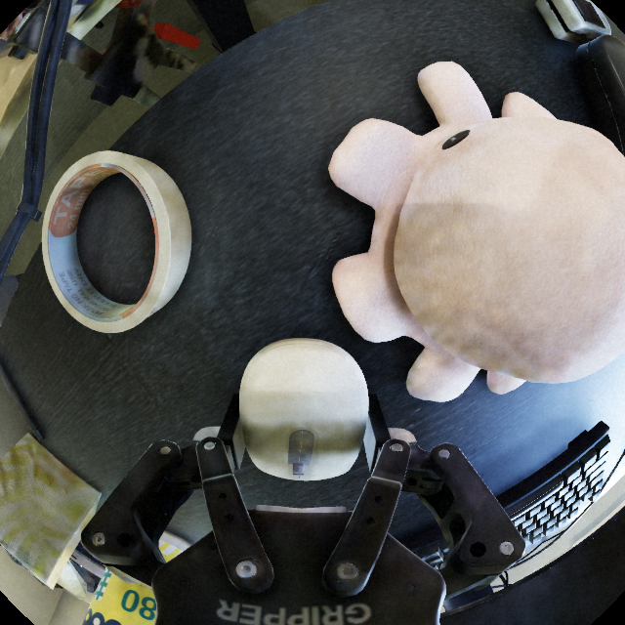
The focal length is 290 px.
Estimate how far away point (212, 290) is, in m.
0.145
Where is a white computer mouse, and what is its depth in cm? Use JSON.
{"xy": [302, 436], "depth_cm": 11.6}
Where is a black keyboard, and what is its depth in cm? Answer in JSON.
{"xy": [536, 516], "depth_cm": 18.3}
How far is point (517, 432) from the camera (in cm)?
18.4
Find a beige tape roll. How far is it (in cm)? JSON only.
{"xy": [103, 318], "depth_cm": 12.3}
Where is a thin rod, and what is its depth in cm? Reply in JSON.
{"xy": [18, 403], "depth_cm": 17.0}
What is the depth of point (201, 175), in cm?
12.6
